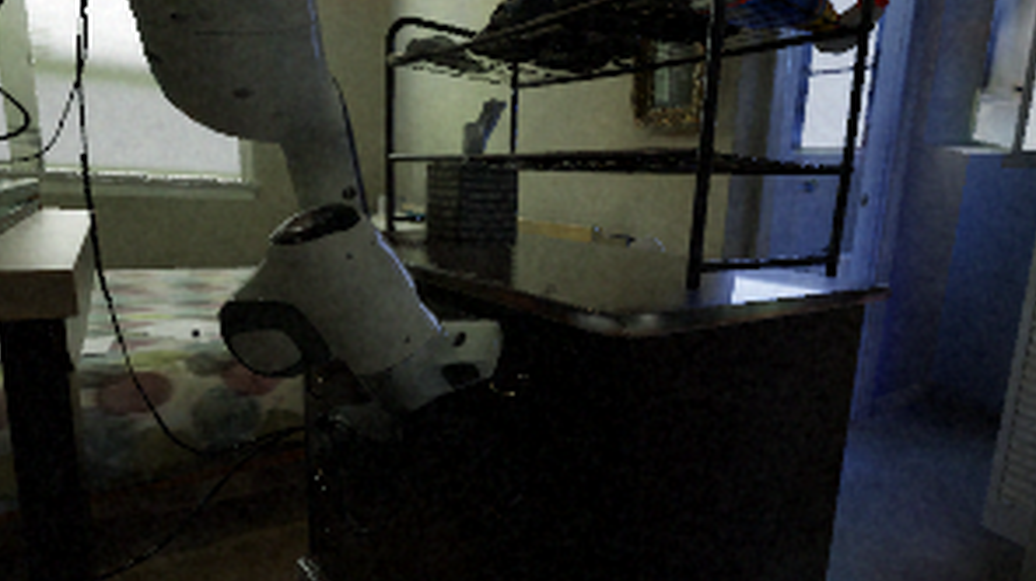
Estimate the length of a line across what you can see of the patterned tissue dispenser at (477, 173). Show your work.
True size: about 14.5 cm
Opposite edges: (427, 173), (517, 173)
Size in pixels = 517 - 427 = 90 px
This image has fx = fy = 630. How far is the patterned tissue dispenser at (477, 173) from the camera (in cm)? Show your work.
Distance = focal length * true size / size in pixels = 630 * 14.5 / 90 = 101.5 cm
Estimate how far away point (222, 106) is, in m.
0.40
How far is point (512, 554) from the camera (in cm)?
69.0
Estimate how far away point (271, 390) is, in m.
1.60
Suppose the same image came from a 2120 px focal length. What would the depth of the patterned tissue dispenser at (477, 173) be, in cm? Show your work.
Distance = focal length * true size / size in pixels = 2120 * 14.5 / 90 = 341.6 cm
